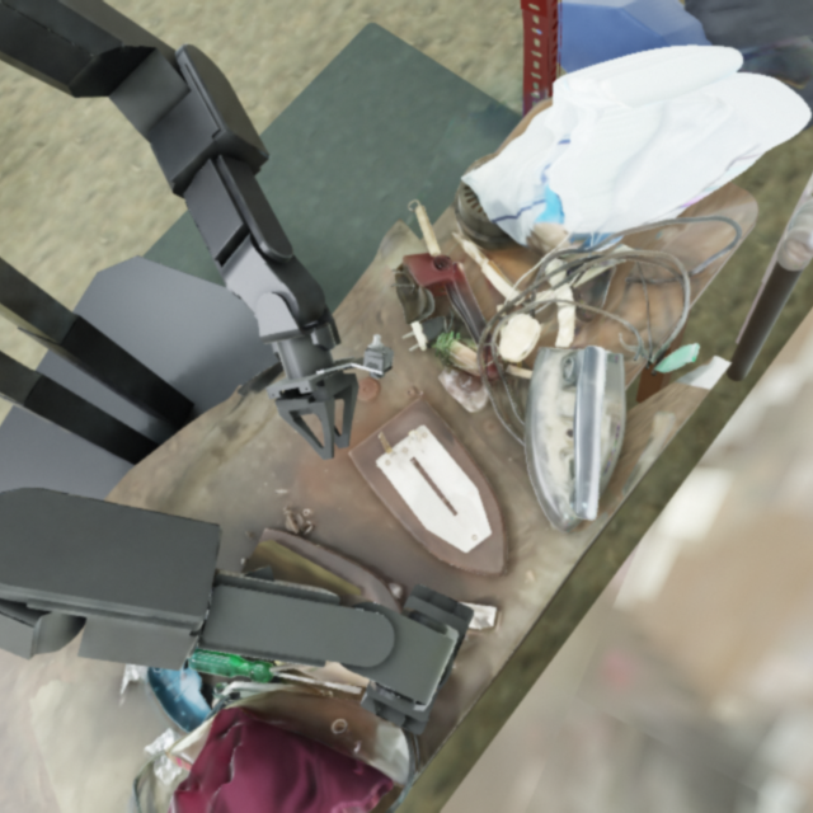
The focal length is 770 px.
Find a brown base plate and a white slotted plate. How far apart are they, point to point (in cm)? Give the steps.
Brown base plate: at (365, 582), depth ≈ 93.6 cm
White slotted plate: at (469, 517), depth ≈ 94.2 cm
Offset across the image ≈ 14.9 cm
Depth offset = 94.2 - 93.6 = 0.6 cm
Distance = √(offset across the image² + depth offset²) = √(14.9² + 0.6²) = 14.9 cm
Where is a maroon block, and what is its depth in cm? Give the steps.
Position in the image: (426, 282)
Edges: (396, 292), (463, 265)
Span in pixels = √((463 - 396)² + (292 - 265)²) = 72 px
Physical span ≈ 10.0 cm
Distance from the camera = focal length × physical span / span in pixels = 770 × 10.0 / 72 = 106.9 cm
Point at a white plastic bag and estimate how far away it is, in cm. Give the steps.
Position in the image: (663, 160)
Edges: (500, 227), (743, 62)
Span in pixels = √((743 - 500)² + (227 - 62)²) = 294 px
Physical span ≈ 33.8 cm
Distance from the camera = focal length × physical span / span in pixels = 770 × 33.8 / 294 = 88.5 cm
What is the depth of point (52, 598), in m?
0.512
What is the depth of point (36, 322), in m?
1.007
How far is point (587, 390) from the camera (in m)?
0.868
